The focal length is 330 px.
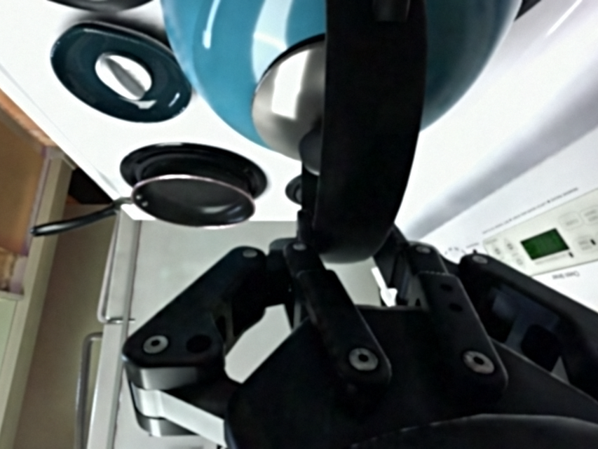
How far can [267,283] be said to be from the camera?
0.118 metres

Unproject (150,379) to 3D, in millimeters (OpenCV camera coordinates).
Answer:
(-33, 35, 73)

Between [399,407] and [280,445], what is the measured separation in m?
0.026

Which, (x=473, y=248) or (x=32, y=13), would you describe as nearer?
(x=32, y=13)

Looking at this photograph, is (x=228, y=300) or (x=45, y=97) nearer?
(x=228, y=300)

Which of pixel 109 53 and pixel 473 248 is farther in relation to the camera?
pixel 473 248

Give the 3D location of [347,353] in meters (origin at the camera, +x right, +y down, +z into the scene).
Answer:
(0.010, 0.028, 0.072)

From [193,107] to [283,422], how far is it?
39.5cm

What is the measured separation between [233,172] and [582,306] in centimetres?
48.3

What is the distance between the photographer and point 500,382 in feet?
0.228

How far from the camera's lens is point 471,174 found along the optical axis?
1.645ft

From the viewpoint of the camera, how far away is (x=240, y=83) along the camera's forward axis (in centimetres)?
17.4

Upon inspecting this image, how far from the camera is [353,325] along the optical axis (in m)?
0.080

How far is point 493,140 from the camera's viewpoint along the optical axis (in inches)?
17.82

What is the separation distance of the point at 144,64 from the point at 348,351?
1.161 feet

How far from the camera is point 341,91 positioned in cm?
10.4

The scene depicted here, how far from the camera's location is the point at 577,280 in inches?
12.42
